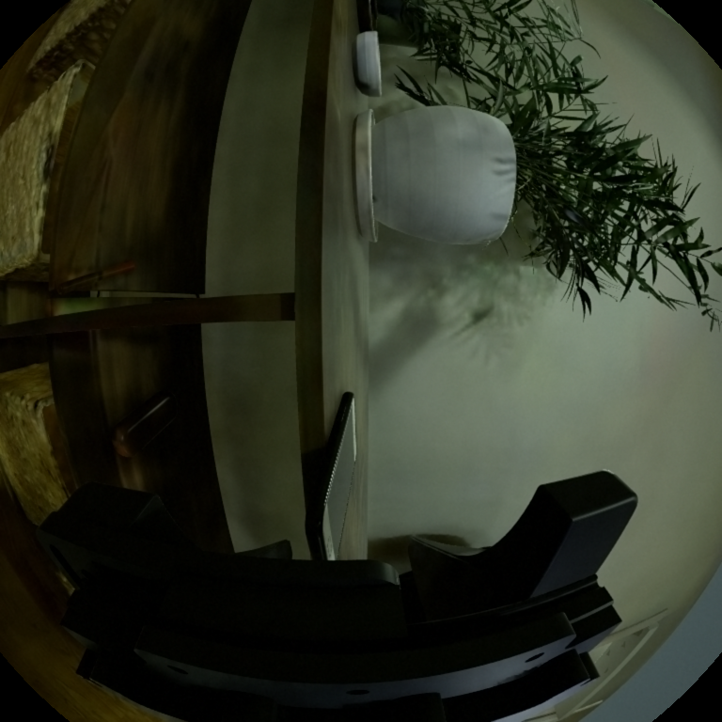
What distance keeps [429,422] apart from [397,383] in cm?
9.5

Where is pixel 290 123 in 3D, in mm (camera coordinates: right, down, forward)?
(-138, -467, 497)

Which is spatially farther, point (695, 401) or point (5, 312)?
point (695, 401)

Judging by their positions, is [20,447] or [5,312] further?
[5,312]

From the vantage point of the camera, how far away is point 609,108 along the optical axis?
1.343 feet

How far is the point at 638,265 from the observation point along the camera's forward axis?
0.471m

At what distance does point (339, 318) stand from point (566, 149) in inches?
13.53

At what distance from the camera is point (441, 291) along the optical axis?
1.731 feet

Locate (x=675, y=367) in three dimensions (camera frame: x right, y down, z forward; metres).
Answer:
(0.739, 0.014, 0.491)

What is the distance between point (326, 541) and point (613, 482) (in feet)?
0.466

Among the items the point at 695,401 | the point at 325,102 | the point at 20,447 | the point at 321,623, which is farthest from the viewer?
the point at 695,401

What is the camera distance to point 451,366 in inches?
21.51

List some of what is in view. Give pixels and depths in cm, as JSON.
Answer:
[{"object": "white disc", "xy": [357, 164], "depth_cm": 26.6}, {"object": "glasses case", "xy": [149, 423], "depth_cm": 37.4}, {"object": "green plant", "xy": [418, 191], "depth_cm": 27.7}, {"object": "small white bowl", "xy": [364, 55], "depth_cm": 23.2}, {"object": "red-tipped stick", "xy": [115, 271], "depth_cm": 30.1}, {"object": "white smartphone", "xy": [322, 522], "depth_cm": 13.8}]

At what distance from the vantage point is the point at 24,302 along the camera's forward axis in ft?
1.240

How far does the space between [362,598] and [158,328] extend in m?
0.517

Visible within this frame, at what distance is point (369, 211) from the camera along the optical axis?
291 millimetres

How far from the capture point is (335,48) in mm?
162

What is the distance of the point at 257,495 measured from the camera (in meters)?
0.630
